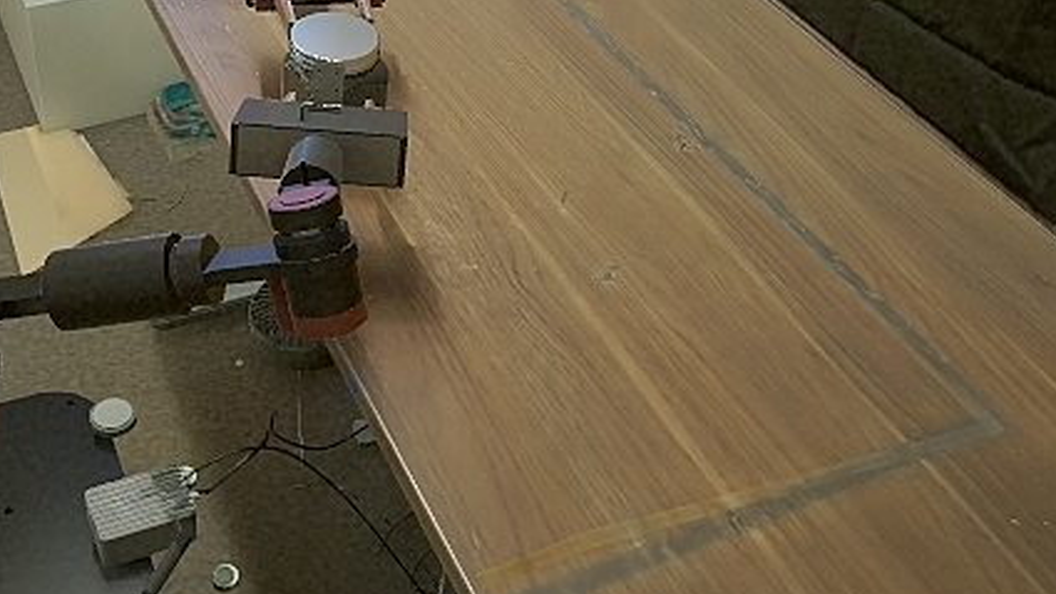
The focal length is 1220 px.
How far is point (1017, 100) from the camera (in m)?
1.251
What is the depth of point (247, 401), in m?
2.081
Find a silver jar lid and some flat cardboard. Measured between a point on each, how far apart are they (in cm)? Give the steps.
Silver jar lid: pixel (311, 45), depth ~ 109.9 cm
Flat cardboard: pixel (55, 165), depth ~ 249.3 cm
Difference across the image ~ 70.4 cm
Depth difference = 249.3 - 109.9 = 139.4 cm
Distance = sqrt(difference across the image**2 + depth difference**2) = sqrt(70.4**2 + 139.4**2) = 156.2 cm
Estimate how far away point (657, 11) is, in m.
1.484
